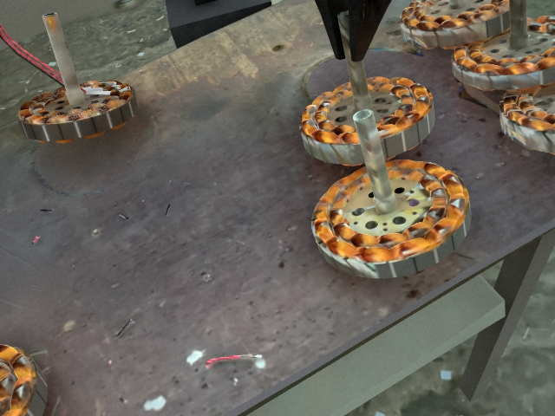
Query: What's the depth to the motor stator at column 410, row 107?
Result: 45.7 cm
Query: Check if point column 276, row 347 is closer to camera than point column 24, row 148. (yes/no)
Result: yes
Query: what is distance between the motor stator at column 410, row 107 and point column 276, row 347
Result: 23.5 cm
